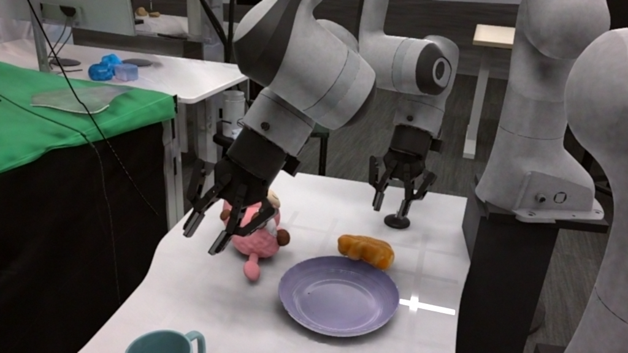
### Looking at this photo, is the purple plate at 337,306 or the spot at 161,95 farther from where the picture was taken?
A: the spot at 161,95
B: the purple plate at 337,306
A

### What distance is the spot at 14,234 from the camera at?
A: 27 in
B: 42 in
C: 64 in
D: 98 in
B

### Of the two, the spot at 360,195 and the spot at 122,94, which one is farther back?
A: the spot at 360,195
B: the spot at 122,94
B

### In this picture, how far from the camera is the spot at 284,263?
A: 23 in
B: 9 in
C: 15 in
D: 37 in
D

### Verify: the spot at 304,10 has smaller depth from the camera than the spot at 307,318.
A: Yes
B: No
A

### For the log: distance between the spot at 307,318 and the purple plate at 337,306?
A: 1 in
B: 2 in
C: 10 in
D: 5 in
B

